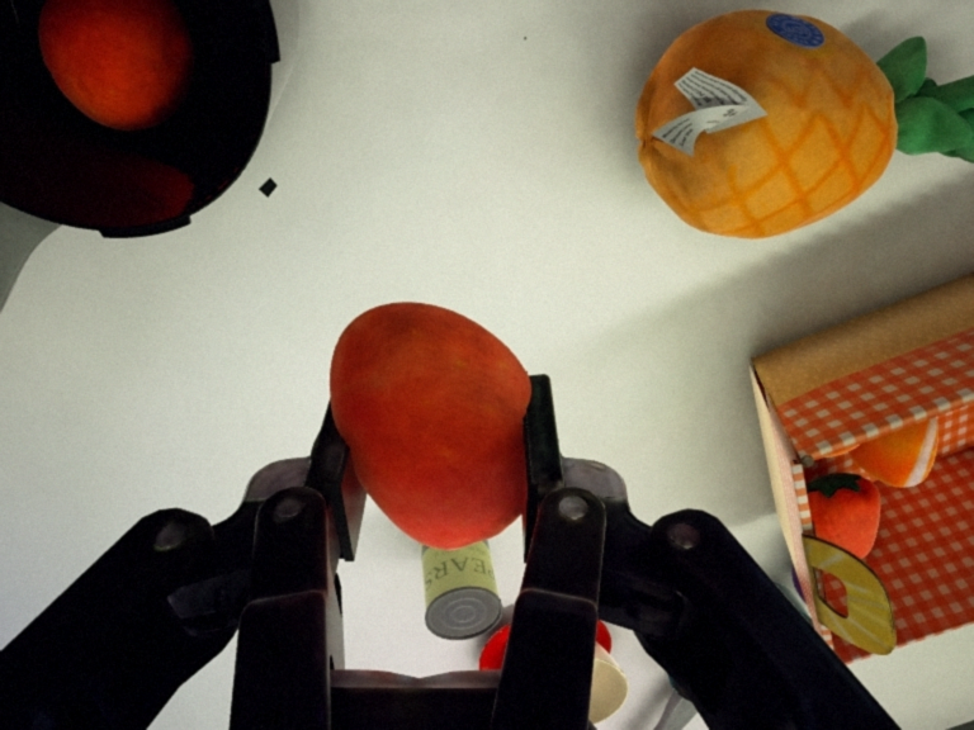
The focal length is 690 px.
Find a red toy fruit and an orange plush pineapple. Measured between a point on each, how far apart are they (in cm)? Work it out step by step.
Red toy fruit: pixel (452, 422), depth ≈ 13.3 cm
Orange plush pineapple: pixel (807, 109), depth ≈ 23.8 cm
Gap across the image ≈ 15.3 cm
Depth gap = 23.8 - 13.3 = 10.5 cm
Total distance = sqrt(gap across the image^2 + depth gap^2) = sqrt(15.3^2 + 10.5^2) = 18.6 cm
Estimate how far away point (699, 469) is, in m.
0.435
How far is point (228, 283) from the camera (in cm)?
32.3
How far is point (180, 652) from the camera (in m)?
0.122
